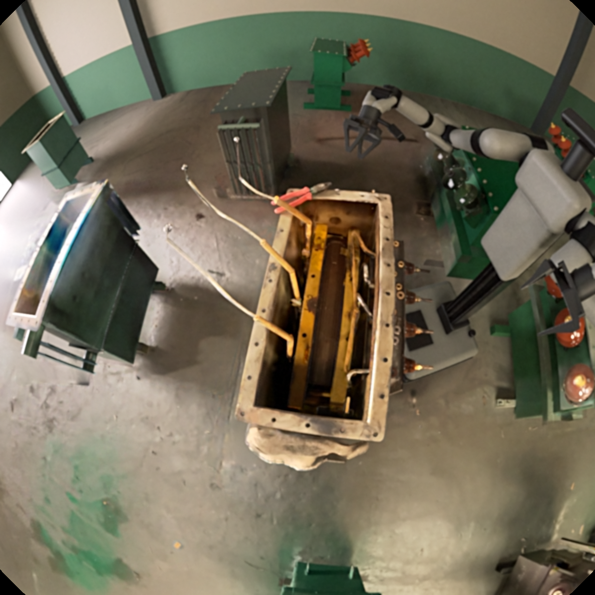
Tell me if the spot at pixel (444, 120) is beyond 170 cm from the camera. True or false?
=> False
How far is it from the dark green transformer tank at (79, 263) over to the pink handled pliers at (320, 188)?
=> Just about 110.9 cm.
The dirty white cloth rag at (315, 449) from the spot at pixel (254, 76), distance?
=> Estimated: 220.3 cm.
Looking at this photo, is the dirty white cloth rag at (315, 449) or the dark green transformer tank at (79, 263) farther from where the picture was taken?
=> Looks like the dark green transformer tank.
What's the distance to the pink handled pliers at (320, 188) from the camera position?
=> It's 90.5 cm away.
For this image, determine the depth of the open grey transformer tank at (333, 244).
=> That's 97.4 cm.
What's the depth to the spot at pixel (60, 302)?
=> The depth is 88.8 cm.
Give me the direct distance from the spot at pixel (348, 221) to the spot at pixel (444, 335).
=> Somewhere around 84.3 cm.
